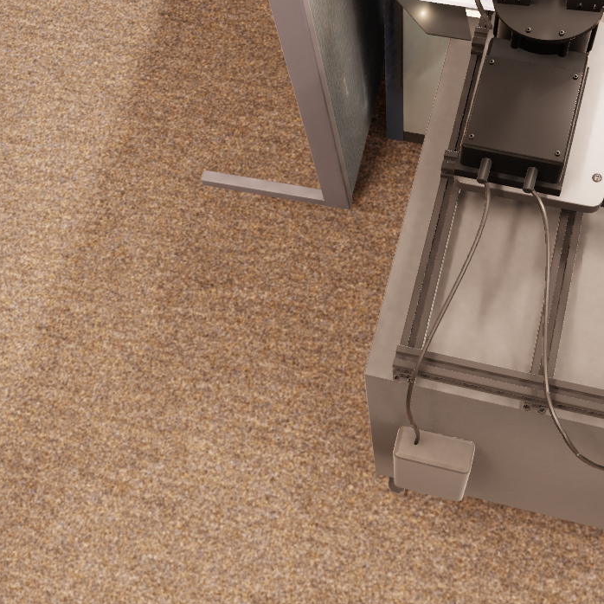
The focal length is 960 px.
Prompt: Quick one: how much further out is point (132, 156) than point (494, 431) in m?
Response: Approx. 0.63 metres.

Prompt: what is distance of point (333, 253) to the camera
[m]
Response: Approx. 1.45 metres.

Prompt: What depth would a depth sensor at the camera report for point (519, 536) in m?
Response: Approx. 1.27 metres.

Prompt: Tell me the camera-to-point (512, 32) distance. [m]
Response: Approx. 0.84 metres.

